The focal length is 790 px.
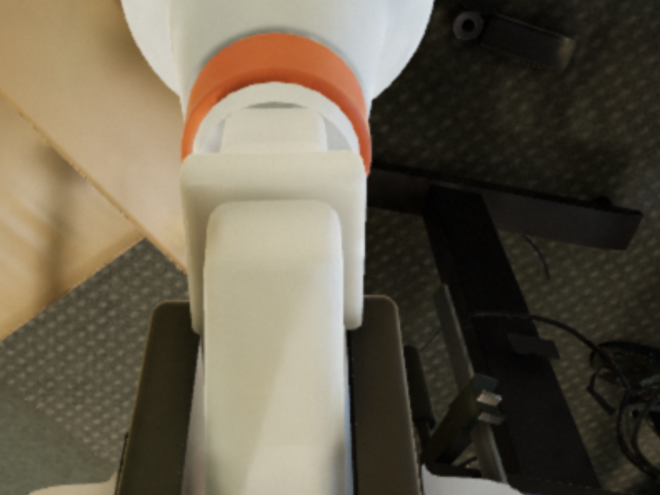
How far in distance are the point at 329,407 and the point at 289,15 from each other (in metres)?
0.077

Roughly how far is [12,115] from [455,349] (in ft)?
1.492

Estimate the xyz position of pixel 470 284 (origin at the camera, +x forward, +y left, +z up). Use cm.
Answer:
(99.9, -17.5, -4.6)

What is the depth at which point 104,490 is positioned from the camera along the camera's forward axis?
0.267ft

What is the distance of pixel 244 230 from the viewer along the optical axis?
0.085 m

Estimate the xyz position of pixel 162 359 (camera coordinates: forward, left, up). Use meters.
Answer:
(0.093, 0.020, -0.013)

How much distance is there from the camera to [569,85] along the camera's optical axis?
122.6 cm

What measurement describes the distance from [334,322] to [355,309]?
0.012m

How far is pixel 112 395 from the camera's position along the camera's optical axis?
5.047ft

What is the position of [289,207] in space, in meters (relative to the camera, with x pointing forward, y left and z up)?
(0.087, 0.005, 0.004)

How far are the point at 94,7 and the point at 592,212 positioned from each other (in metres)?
0.979

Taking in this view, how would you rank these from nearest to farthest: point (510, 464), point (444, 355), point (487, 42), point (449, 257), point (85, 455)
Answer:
1. point (510, 464)
2. point (449, 257)
3. point (487, 42)
4. point (444, 355)
5. point (85, 455)

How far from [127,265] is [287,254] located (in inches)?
52.67

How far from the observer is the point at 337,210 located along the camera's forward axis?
8.9cm

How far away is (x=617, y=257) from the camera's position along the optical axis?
140.5 cm

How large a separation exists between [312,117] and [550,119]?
3.960ft

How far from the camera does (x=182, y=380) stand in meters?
0.090

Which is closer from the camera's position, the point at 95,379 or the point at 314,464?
the point at 314,464

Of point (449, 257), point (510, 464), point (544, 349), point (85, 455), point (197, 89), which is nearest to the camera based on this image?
point (197, 89)

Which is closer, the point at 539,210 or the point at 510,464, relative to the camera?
the point at 510,464

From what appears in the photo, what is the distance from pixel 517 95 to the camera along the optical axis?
4.041 ft

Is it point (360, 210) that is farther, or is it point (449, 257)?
point (449, 257)

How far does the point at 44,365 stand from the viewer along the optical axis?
1.491 metres
